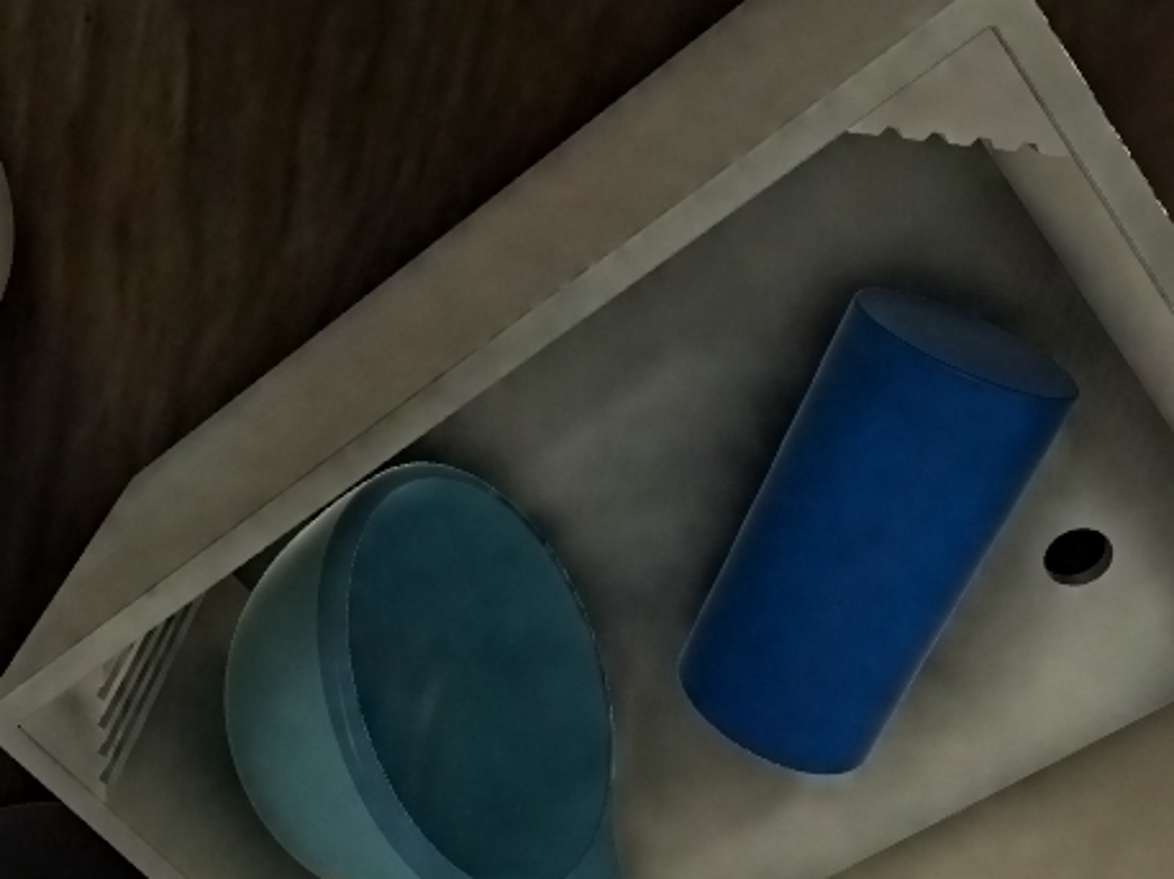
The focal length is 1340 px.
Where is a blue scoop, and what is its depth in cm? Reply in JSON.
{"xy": [447, 752], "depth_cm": 20.5}
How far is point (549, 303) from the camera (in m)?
0.13
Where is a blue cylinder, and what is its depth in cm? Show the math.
Pixel: (890, 501)
Endpoints: (760, 758), (980, 318)
Apparent size = √((980 − 760)² + (758 − 318)²) = 492 px
Actual size ≈ 6.5 cm
Depth = focal length × actual size ÷ apparent size = 1340 × 6.5 ÷ 492 = 17.7 cm
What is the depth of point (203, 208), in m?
0.19
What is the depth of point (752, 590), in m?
0.18
